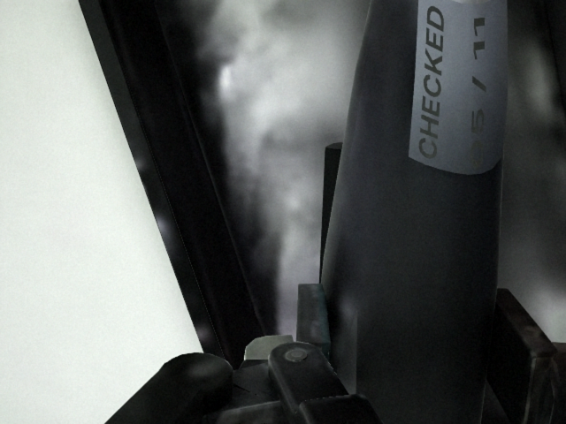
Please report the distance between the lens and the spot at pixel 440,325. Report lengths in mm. 146mm.
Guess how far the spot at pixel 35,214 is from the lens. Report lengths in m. 0.235m.
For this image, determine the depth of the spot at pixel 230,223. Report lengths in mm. 216mm.
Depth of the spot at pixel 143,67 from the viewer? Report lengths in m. 0.190m.
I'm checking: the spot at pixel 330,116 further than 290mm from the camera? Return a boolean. False
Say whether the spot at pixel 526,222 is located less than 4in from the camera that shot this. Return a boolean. False
